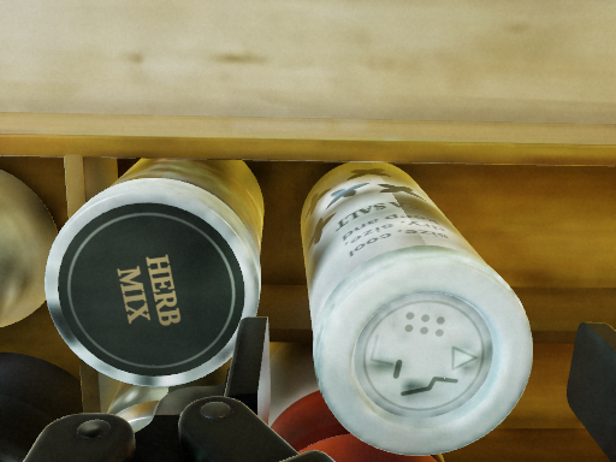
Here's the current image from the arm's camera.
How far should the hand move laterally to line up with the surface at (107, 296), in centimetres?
7.7 cm left
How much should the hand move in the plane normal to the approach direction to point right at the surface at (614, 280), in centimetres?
9.7 cm right; 2.3 cm down
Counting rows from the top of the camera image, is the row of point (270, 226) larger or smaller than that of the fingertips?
smaller
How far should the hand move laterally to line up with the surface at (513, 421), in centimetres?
6.2 cm right
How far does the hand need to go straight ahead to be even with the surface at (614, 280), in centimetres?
9.9 cm
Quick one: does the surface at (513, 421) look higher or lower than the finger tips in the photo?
lower
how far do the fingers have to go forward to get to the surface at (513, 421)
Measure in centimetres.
9.8 cm
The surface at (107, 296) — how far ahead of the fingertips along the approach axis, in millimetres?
10 mm
